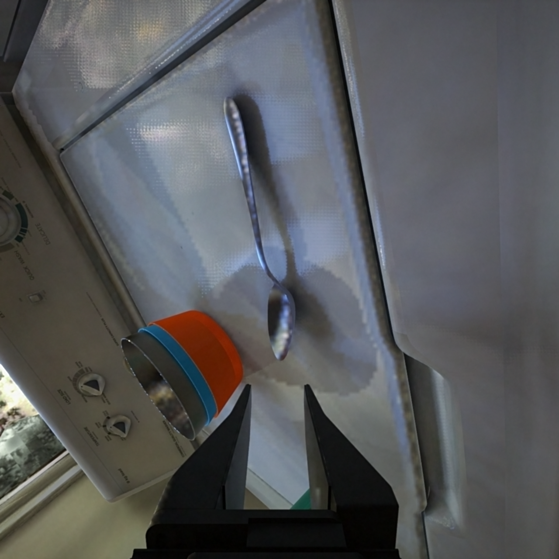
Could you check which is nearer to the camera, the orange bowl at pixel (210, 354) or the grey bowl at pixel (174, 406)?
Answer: The orange bowl
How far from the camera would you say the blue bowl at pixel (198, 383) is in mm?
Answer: 295 mm
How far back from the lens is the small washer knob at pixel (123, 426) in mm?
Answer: 575 mm
